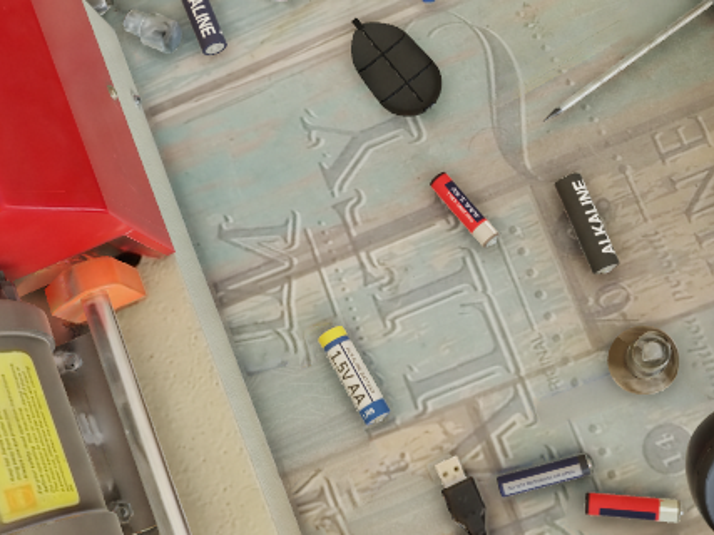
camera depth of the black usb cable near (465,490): 58 centimetres
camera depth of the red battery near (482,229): 60 centimetres
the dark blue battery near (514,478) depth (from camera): 58 centimetres
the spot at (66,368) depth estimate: 55 centimetres
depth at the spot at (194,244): 64 centimetres
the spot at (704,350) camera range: 58 centimetres
